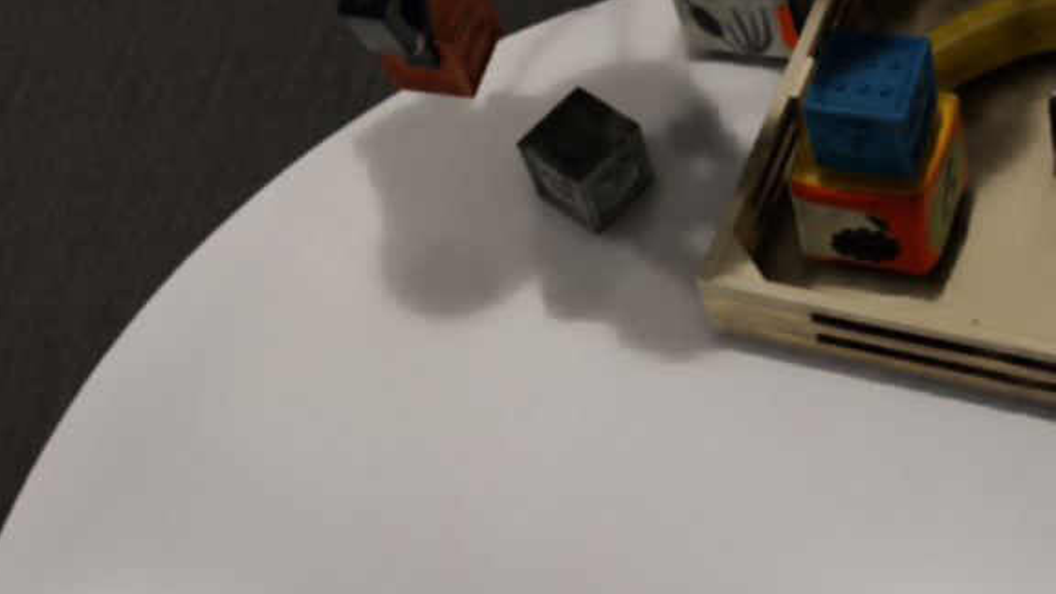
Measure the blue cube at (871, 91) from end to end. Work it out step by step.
Physical size ≈ 7.4 cm
Endpoints: (861, 172), (879, 33)
Size in pixels = √((879 − 861)² + (172 − 33)²) = 140 px
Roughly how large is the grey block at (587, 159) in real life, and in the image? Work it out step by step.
Physical size ≈ 7.6 cm
Endpoints: (544, 116), (631, 203)
Size in pixels = √((631 − 544)² + (203 − 116)²) = 123 px
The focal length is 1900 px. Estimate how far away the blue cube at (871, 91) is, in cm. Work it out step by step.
Depth = focal length × physical size ÷ size in pixels = 1900 × 7.4 ÷ 140 = 100.4 cm
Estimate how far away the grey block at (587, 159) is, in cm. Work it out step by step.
Depth = focal length × physical size ÷ size in pixels = 1900 × 7.6 ÷ 123 = 117.4 cm
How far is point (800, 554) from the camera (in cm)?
101.9
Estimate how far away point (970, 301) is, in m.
1.06
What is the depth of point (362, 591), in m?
1.08
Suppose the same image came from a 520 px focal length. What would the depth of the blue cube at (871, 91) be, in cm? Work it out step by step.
Depth = focal length × physical size ÷ size in pixels = 520 × 7.4 ÷ 140 = 27.5 cm
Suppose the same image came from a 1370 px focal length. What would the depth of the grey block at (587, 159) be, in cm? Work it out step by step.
Depth = focal length × physical size ÷ size in pixels = 1370 × 7.6 ÷ 123 = 84.7 cm
